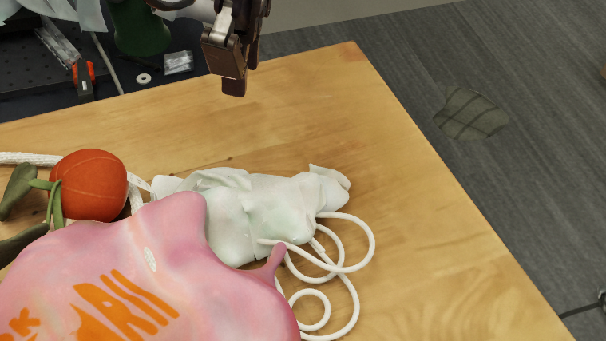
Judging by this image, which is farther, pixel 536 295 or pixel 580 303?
pixel 580 303

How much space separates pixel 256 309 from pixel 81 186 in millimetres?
209

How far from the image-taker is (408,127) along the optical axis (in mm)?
857

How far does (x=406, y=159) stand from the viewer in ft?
2.70

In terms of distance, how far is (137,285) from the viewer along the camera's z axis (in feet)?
2.01

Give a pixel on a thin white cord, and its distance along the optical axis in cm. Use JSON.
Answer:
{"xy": [364, 261], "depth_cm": 67.8}

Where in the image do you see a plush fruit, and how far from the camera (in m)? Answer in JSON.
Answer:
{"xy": [75, 190], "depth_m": 0.676}

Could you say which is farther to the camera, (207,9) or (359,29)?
(359,29)

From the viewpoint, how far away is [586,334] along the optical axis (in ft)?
5.51

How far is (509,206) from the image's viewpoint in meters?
1.92

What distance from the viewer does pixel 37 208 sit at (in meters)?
0.74

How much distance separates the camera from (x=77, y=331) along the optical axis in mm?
566

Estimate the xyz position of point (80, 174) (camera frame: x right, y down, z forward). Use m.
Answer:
(-0.212, 0.004, 0.679)

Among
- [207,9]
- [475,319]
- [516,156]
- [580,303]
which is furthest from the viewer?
[516,156]

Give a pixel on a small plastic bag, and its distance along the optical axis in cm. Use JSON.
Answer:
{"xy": [184, 63], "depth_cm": 105.6}

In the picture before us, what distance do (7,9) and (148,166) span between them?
15.62 inches

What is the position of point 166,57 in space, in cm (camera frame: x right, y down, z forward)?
(-20.3, -16.9, 106.3)

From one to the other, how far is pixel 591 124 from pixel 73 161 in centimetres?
182.7

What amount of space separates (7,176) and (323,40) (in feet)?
5.45

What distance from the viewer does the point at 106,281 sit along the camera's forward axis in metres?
0.61
